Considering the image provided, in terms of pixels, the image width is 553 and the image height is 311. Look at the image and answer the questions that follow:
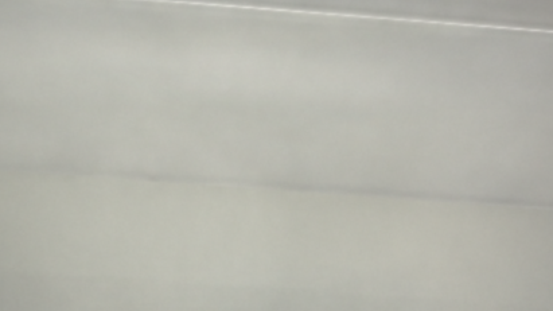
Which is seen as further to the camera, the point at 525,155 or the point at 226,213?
the point at 226,213

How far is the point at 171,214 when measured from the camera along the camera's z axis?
1.027 feet

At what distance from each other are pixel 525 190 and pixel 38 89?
0.585 feet

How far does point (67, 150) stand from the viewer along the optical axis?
299 millimetres

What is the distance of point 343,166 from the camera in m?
0.305

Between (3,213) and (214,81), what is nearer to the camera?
(214,81)

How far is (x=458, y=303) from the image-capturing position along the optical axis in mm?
309

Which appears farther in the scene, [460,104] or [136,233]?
[136,233]

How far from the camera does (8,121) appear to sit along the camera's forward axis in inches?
11.14

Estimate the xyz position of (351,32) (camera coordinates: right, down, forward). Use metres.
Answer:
(0.021, -0.034, 0.238)

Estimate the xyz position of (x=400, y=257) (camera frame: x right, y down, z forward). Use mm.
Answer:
(45, 38, 315)

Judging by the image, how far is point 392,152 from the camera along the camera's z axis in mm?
296

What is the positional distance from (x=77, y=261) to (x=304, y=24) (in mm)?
126

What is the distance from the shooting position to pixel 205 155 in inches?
11.83

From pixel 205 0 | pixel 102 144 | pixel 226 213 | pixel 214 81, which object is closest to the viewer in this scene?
pixel 205 0

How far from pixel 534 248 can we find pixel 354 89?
11.0cm

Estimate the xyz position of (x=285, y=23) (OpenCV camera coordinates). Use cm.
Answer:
(0.3, -3.6, 23.5)

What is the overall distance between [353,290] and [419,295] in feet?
0.079

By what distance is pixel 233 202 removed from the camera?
31.8 centimetres

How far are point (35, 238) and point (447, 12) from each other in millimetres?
164

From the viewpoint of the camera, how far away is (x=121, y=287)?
0.297m

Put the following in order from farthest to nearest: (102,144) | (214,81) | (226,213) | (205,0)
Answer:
(226,213)
(102,144)
(214,81)
(205,0)

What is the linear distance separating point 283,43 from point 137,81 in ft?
0.160
